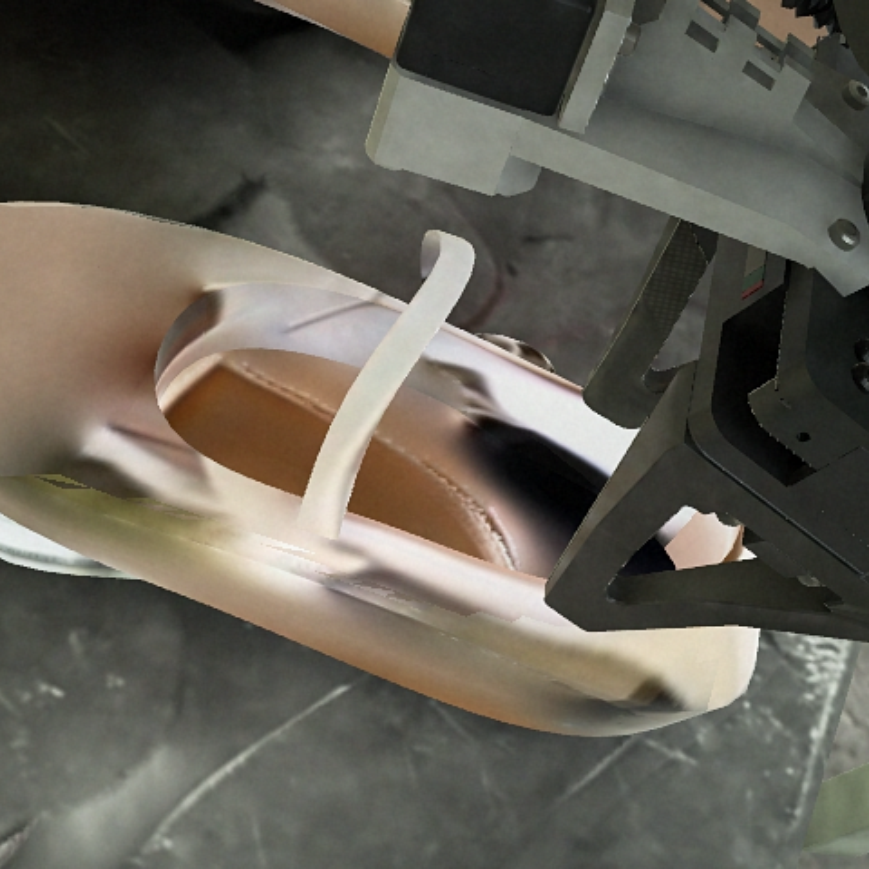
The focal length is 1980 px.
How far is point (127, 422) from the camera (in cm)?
48.7
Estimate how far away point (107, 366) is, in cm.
49.6
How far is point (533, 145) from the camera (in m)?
0.338
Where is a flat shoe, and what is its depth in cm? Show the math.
Location: (415, 572)
Edges: (235, 615), (369, 287)
Size in pixels = √((369 - 235)² + (615 - 287)²) = 354 px
Physical size ≈ 9.2 cm
Distance = focal length × physical size / size in pixels = 1980 × 9.2 / 354 = 51.5 cm
